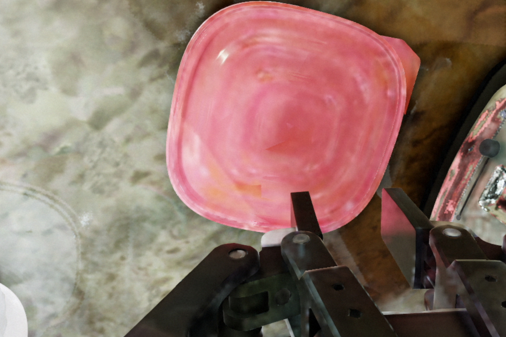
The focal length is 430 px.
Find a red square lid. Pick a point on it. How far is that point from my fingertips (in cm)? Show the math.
Where the fingertips would meet: pixel (343, 212), depth ≈ 16.9 cm
Red square lid: pixel (232, 134), depth ≈ 28.7 cm
Forward = object depth - fingertip depth = 28.7 - 16.9 = 11.8 cm
Right of the fingertips ≈ -5.1 cm
Down from the fingertips ≈ -3.6 cm
Distance = √(forward² + right² + down²) = √(11.8² + (-5.1)² + (-3.6)²) = 13.3 cm
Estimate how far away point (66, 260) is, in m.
0.315
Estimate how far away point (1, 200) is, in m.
0.292
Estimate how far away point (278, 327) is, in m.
0.365
